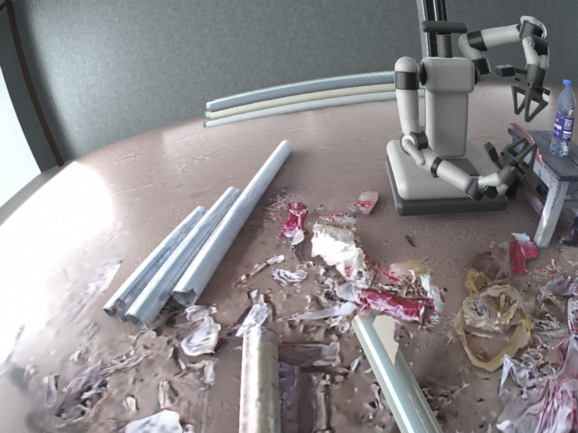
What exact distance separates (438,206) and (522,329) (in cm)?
56.7

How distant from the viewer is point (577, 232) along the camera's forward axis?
0.732 m

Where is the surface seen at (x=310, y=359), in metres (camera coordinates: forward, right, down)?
(0.725, 0.059, 0.390)

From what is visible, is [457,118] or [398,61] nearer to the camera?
[398,61]

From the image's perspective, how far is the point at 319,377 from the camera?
0.674 meters

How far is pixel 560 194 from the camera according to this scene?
0.679m

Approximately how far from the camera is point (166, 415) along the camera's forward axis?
59.7cm

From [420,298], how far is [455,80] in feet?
2.532

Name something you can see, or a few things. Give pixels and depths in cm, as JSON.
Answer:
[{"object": "crumpled whitish sheet", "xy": [325, 243], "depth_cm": 104.1}, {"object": "flat greyish-purple scrap", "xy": [287, 388], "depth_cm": 64.0}, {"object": "stained beige pipe", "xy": [266, 415], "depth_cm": 53.4}, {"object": "big pale pipe", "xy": [227, 231], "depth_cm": 115.8}, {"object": "long tube", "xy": [404, 414], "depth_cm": 48.1}]

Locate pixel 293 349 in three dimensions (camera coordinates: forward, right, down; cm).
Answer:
(76.0, 1.2, 37.7)

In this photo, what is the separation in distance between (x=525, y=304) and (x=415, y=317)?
0.382 metres

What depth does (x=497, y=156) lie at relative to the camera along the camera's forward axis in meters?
0.615

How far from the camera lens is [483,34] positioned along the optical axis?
2.461ft

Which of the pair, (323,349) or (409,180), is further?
(409,180)

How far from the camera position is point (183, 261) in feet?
3.426

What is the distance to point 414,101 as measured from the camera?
0.864 metres

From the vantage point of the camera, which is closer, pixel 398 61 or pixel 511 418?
pixel 511 418

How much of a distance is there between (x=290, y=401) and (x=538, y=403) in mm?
641
